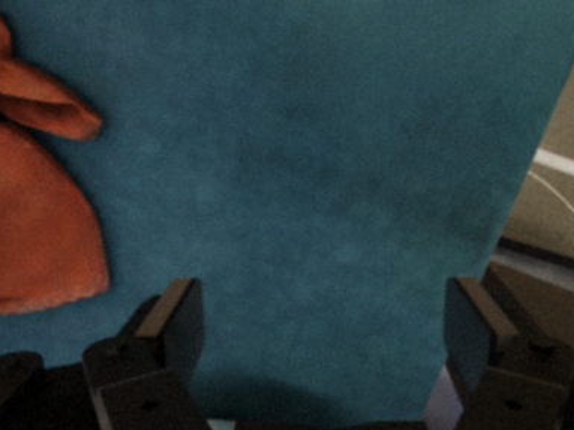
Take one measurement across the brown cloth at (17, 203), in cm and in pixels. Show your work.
Physical size: about 15.8 cm
Edges: (17, 59), (17, 314)
Size in the image = 314 - 59 = 255 px
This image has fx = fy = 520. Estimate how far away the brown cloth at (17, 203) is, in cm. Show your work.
Distance from the camera = focal length * physical size / size in the image = 520 * 15.8 / 255 = 32.2 cm
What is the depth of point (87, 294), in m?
0.34
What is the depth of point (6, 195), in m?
0.31
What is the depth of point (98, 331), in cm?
35.8
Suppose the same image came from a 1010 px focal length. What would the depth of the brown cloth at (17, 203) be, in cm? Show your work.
Distance from the camera = focal length * physical size / size in the image = 1010 * 15.8 / 255 = 62.6 cm
